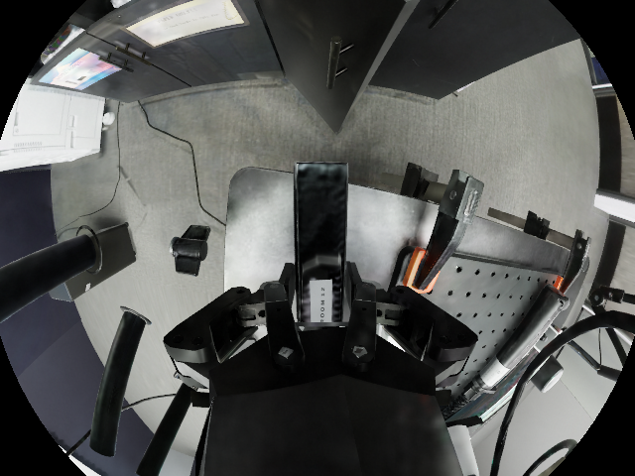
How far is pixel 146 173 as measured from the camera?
0.914 m

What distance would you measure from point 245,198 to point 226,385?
15.0 cm

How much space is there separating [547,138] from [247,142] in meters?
1.755

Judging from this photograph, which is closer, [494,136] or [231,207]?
[231,207]

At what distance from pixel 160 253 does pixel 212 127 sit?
0.716 meters

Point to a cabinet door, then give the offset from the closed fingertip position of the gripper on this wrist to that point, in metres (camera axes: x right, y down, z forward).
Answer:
(129, 81), offset (-0.705, -0.612, 0.330)

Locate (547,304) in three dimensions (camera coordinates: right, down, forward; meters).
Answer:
(0.282, 0.082, 0.170)

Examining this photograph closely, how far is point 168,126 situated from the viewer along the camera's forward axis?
85.2 cm

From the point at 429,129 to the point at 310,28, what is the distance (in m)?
0.811

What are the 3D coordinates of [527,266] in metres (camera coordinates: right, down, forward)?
(0.265, 0.036, 0.201)

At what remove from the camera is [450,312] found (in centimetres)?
20.1

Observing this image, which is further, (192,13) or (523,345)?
(192,13)

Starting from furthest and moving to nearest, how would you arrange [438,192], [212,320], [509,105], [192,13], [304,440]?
[509,105] → [192,13] → [438,192] → [212,320] → [304,440]

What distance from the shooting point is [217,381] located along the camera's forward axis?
0.064 metres

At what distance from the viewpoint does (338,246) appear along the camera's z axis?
0.390 ft

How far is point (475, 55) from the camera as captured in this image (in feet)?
1.124

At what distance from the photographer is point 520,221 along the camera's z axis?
295mm

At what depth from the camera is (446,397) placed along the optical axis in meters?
0.073
